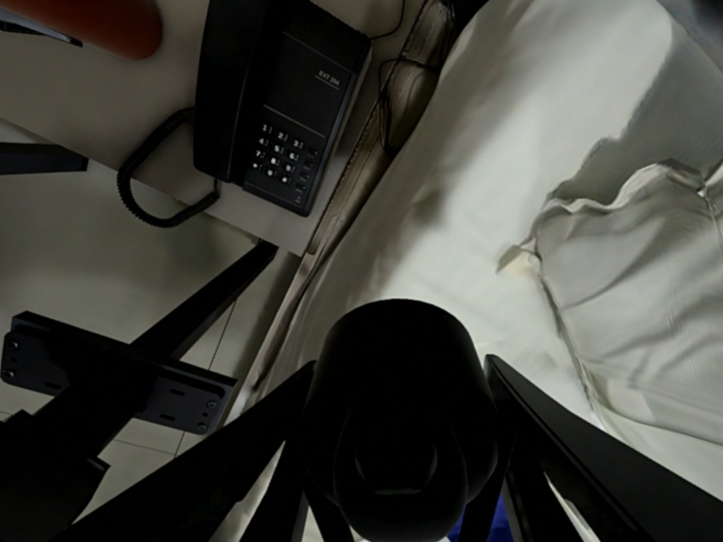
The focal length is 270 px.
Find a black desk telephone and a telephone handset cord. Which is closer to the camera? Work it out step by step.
Black desk telephone: at (303, 111), depth ≈ 28.2 cm
Telephone handset cord: at (161, 222), depth ≈ 34.8 cm
Comparison: 28.2 < 34.8
Closer to the camera: black desk telephone
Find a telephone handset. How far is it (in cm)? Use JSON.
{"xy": [236, 32], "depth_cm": 23.5}
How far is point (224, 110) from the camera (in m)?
0.260
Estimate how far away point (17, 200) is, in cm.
66.3
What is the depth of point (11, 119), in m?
0.302
